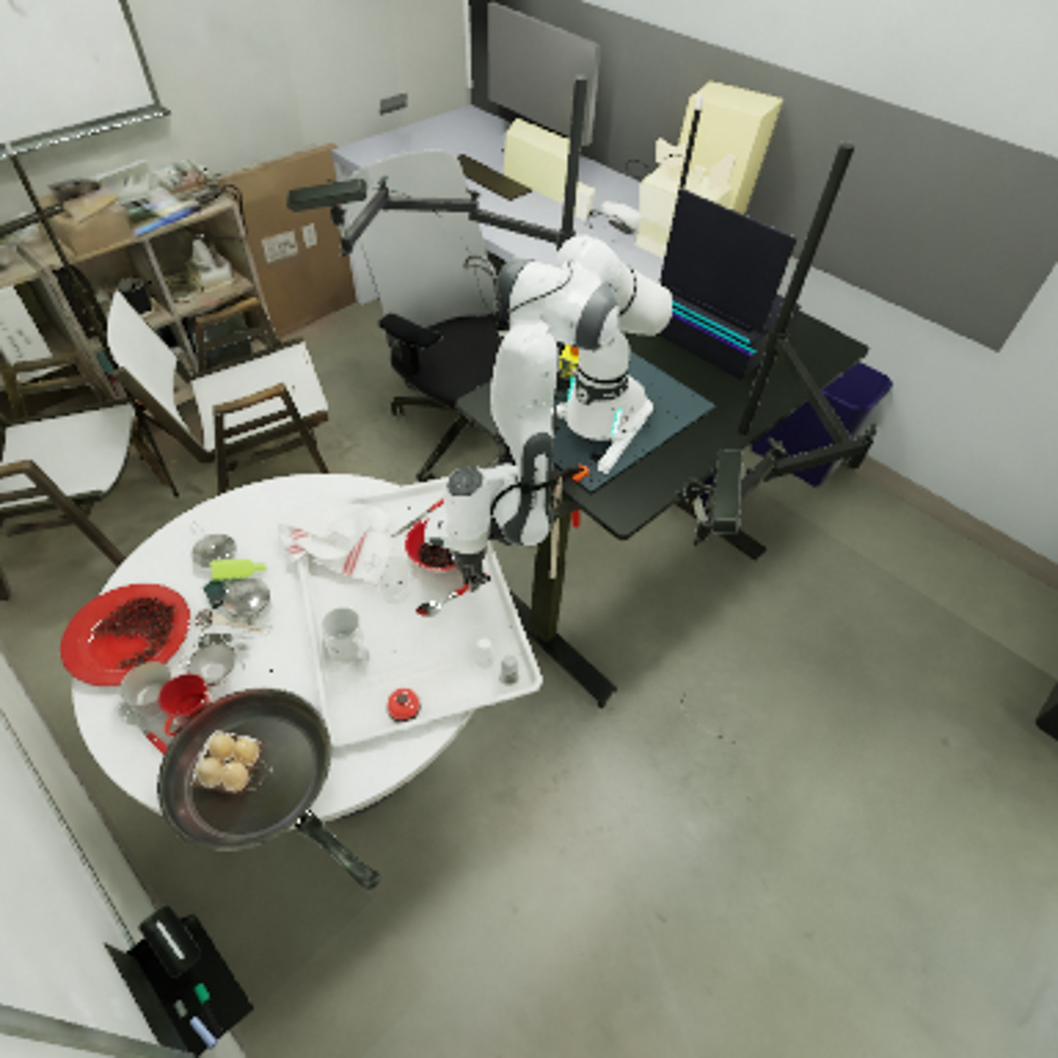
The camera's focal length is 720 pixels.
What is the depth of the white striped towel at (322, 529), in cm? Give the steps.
True size ≈ 19.7 cm
Edges: (286, 548), (360, 511)
Size in pixels = √((360 - 286)² + (548 - 511)²) = 83 px
Distance = focal length × true size / size in pixels = 720 × 19.7 / 83 = 170.9 cm
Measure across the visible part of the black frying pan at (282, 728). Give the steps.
True size ≈ 26.9 cm
Edges: (265, 842), (300, 697)
Size in pixels = √((300 - 265)² + (842 - 697)²) = 149 px
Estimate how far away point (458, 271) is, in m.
2.662
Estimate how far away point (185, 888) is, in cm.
191.3
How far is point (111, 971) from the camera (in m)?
1.144
